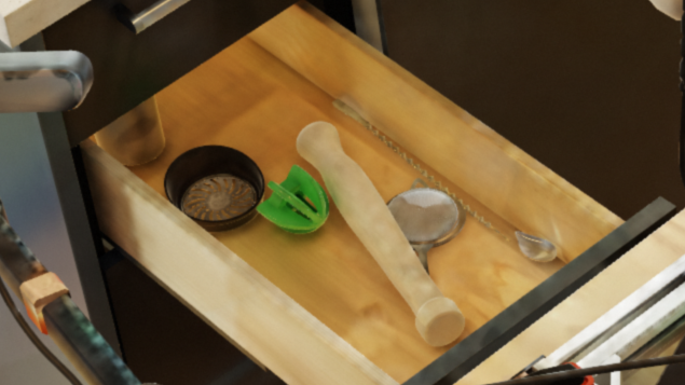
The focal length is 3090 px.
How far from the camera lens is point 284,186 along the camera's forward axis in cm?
275.2

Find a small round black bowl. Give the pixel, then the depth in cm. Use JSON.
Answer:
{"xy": [228, 160], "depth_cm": 282.7}

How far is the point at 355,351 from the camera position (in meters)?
2.540

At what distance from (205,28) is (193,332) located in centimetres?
34.5

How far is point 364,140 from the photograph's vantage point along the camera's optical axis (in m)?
2.854

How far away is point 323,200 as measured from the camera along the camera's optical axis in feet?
9.015

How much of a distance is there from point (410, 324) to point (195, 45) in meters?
0.318

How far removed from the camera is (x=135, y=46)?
2702 millimetres

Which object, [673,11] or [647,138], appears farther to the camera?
[647,138]

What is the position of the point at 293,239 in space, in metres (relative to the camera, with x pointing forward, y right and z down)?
(2.771, -0.044, 0.043)

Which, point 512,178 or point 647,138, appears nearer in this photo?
point 512,178

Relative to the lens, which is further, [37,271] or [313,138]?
[313,138]

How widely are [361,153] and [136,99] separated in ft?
0.759

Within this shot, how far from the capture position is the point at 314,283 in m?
2.729

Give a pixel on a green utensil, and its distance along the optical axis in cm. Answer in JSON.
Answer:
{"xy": [305, 186], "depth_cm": 275.3}

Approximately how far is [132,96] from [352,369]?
0.358 meters

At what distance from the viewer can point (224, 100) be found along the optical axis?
291.5cm

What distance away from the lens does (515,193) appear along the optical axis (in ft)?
8.917

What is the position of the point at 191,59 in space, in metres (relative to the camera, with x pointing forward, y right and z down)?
(2.759, -0.135, -0.119)
